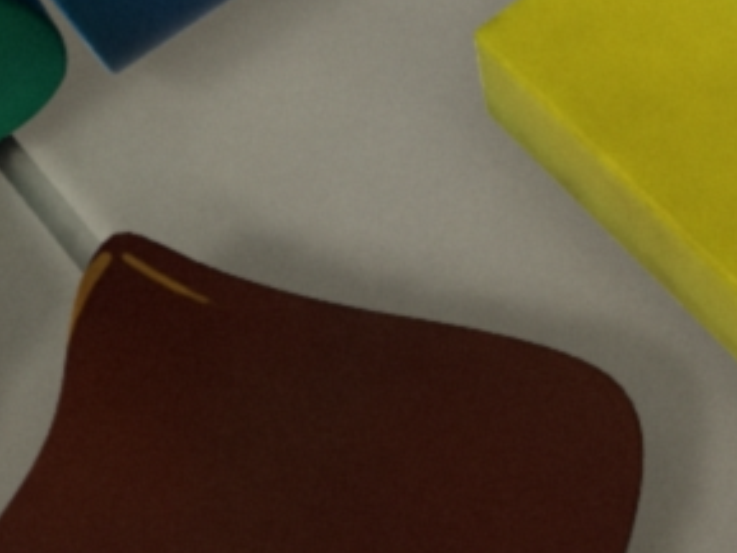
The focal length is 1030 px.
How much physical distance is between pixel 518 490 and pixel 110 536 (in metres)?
0.040

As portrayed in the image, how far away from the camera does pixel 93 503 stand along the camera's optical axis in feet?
0.352

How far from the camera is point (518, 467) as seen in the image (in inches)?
3.92

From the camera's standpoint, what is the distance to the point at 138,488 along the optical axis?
0.350ft

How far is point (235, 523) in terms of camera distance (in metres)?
0.103

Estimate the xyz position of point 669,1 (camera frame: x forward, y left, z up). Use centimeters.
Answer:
(11.1, -3.4, 3.1)

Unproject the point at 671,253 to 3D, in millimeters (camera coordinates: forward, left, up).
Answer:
(106, -32, 2)

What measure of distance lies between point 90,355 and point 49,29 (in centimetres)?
4.3

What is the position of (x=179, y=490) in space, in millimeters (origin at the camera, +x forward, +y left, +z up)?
(106, 18, -21)

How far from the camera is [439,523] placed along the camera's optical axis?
9.9cm

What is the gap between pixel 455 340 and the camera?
0.106 meters

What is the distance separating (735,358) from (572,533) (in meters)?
0.030

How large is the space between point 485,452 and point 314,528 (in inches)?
0.70

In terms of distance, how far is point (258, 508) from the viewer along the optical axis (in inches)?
4.07

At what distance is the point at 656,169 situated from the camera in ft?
0.340

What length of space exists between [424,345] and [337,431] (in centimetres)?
1.2

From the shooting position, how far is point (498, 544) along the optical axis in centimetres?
9.7
